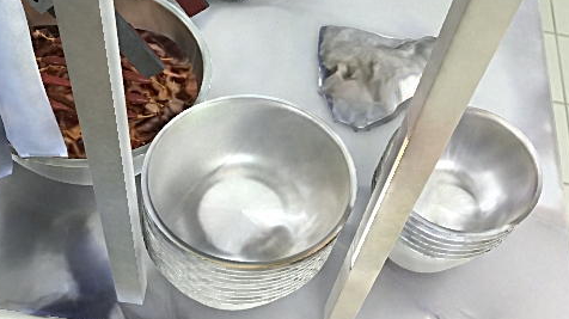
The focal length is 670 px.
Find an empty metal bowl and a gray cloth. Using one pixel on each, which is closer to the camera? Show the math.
Empty metal bowl: at (251, 202), depth ~ 59.0 cm
Gray cloth: at (390, 65), depth ~ 77.9 cm
Depths: 59.0 < 77.9
Closer: empty metal bowl
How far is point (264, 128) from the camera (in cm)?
59.8
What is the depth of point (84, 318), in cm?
61.0
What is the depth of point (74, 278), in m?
0.63
